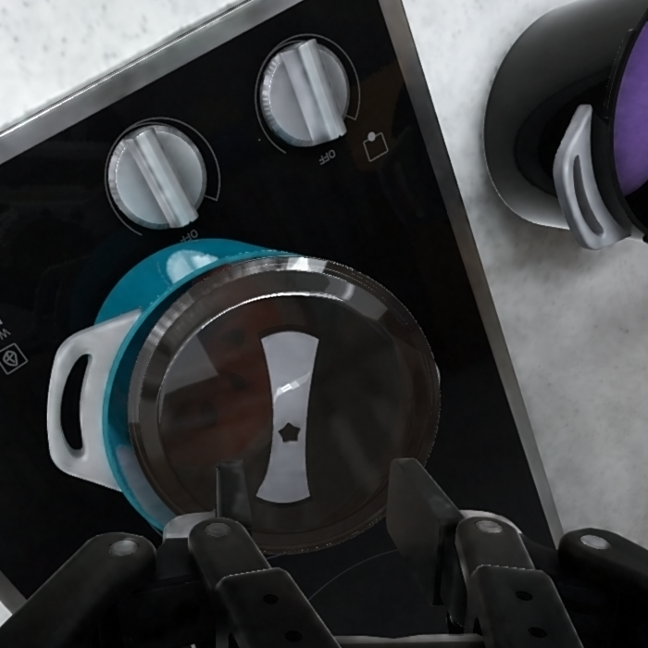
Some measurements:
* **forward reach from fingertips to the stove knob at <311, 87>:** 12 cm.
* **the spot at <524, 230> ahead of fingertips along the gripper's axis:** 19 cm.
* **forward distance from the jaw tips along the approach axis to the spot at <634, 464>:** 23 cm.
* **the spot at <471, 404> camera depth:** 36 cm.
* **shift to point the gripper at the spot at <524, 230>:** 14 cm right, 6 cm up.
